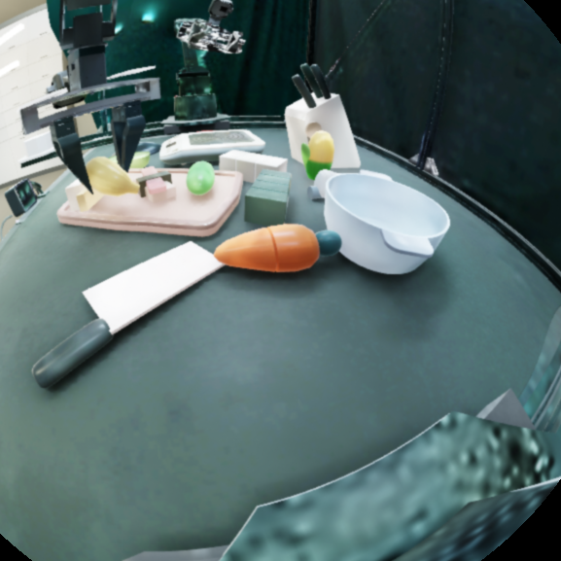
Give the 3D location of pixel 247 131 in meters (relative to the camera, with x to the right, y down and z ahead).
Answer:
(-0.063, -0.301, 0.459)

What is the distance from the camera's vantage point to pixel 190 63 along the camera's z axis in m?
0.55

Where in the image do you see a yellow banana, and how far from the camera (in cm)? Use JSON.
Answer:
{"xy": [99, 173], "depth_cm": 18.5}

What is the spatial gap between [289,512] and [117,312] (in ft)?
0.48

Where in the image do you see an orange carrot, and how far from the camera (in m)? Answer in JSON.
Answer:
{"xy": [302, 250], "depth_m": 0.181}

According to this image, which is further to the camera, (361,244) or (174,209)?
(174,209)

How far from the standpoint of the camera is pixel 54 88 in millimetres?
148

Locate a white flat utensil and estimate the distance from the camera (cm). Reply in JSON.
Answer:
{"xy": [162, 274], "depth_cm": 17.8}

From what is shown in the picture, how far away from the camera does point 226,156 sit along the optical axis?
32.7cm

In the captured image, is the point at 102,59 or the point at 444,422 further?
the point at 102,59

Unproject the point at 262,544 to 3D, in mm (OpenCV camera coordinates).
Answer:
(-2, 80, 49)

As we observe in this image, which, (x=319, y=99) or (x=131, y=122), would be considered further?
(x=319, y=99)

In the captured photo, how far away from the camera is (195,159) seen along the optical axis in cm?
36.6

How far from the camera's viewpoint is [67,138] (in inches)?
5.59

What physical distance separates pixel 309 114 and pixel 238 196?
19.3cm

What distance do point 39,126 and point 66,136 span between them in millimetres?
29

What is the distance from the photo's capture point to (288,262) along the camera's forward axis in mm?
181

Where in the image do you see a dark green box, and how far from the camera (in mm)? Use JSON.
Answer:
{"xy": [266, 188], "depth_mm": 250}

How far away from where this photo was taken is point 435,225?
22.2 cm

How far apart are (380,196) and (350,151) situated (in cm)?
20.4

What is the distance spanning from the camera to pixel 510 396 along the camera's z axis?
0.09 metres

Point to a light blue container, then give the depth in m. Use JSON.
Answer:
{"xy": [372, 231], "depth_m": 0.175}
